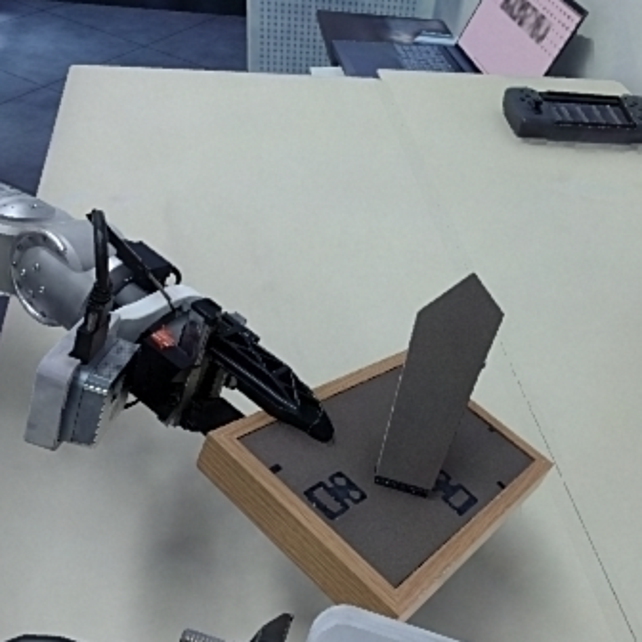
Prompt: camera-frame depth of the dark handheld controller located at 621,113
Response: 934 millimeters.

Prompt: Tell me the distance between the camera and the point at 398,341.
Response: 609 millimeters.

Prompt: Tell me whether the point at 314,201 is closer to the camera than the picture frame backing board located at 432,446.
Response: Nope.

